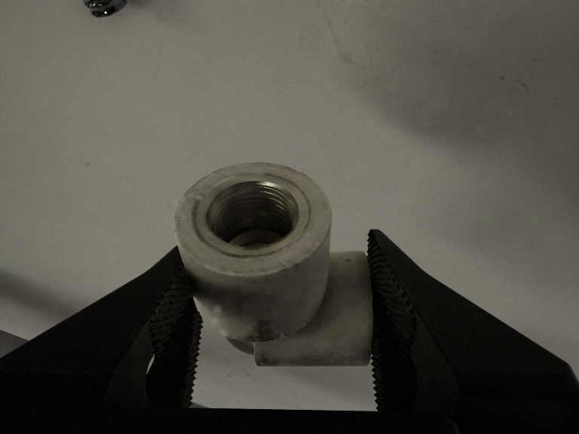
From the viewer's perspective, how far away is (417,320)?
0.304 ft

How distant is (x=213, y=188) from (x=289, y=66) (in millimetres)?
108

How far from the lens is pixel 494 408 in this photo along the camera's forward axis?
0.073 meters

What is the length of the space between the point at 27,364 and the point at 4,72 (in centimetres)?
22.6

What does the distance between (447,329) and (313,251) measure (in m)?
0.034

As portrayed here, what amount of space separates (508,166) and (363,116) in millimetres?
71

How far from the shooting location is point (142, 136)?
26.7 cm

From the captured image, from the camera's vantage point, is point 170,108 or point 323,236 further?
point 170,108

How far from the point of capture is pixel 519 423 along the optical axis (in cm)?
7.5

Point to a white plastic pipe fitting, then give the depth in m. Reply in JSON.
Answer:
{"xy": [288, 290], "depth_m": 0.112}

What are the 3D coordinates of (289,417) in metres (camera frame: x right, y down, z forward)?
(0.000, 0.028, 0.069)

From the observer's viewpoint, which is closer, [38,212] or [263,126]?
[263,126]

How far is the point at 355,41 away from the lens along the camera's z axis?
0.198m

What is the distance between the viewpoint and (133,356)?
3.32 inches

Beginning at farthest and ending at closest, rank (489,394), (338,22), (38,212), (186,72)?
1. (38,212)
2. (186,72)
3. (338,22)
4. (489,394)

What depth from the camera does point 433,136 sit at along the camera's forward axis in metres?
0.226

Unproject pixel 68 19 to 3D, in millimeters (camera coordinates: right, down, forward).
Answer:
(-97, -87, 219)

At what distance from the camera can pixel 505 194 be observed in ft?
0.802
